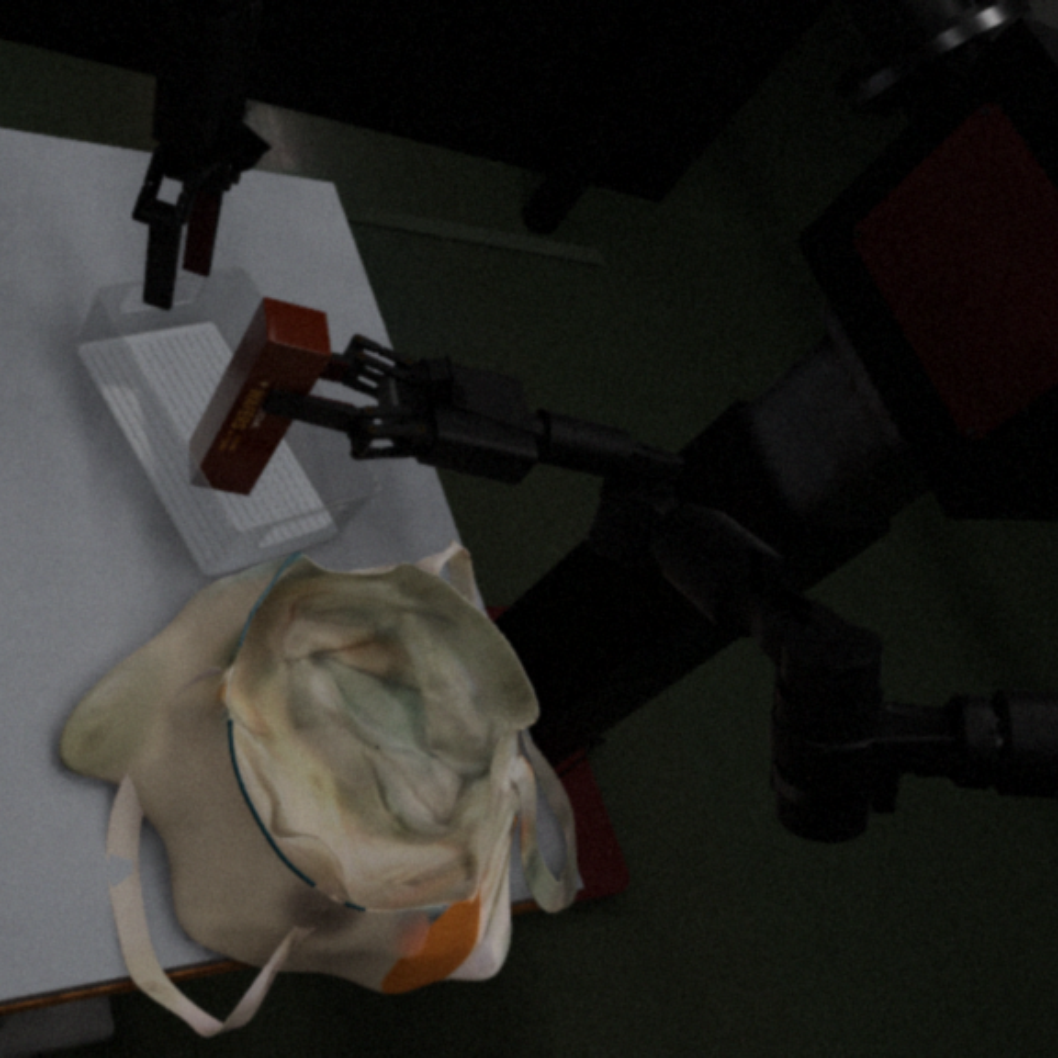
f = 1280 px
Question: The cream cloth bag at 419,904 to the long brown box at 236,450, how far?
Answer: 38.7 centimeters

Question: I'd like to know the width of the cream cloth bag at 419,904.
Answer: 34.9 centimeters

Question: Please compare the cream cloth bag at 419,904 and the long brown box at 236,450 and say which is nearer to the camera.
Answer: the cream cloth bag

